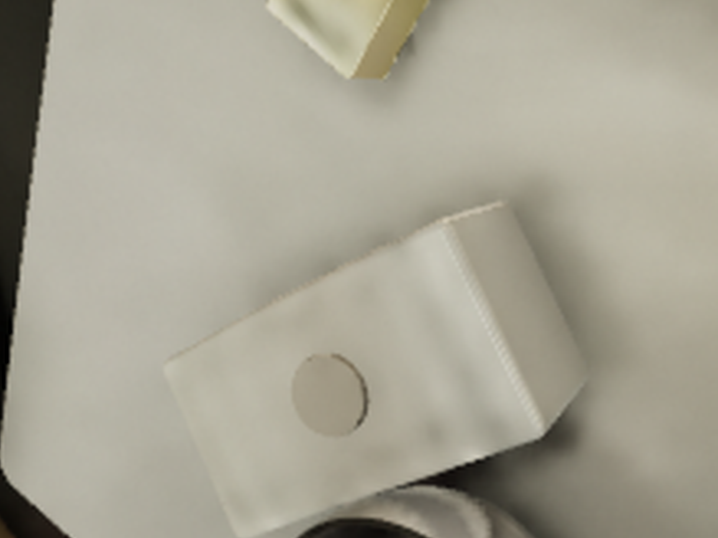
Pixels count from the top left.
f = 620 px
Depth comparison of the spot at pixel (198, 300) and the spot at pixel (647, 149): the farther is the spot at pixel (198, 300).
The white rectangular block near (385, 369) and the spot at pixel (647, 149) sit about 0.058 meters from each other.
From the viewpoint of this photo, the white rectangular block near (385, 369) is 0.113 meters away.
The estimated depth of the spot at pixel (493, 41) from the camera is 0.109 meters.
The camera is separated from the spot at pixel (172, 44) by 0.166 meters.
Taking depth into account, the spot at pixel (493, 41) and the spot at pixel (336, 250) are 0.060 meters apart.
